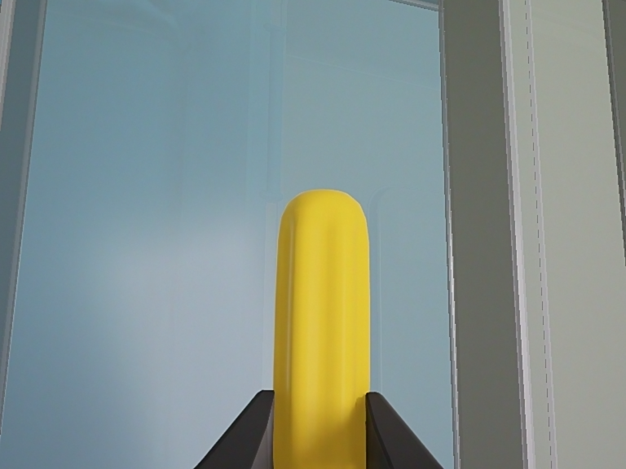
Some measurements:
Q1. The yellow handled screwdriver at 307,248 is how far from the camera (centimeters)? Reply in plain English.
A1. It's roughly 10.6 cm from the lens.

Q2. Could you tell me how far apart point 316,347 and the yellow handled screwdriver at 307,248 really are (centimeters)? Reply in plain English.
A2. About 1.8 cm.

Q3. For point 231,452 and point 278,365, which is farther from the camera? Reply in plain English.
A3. It would be point 278,365.

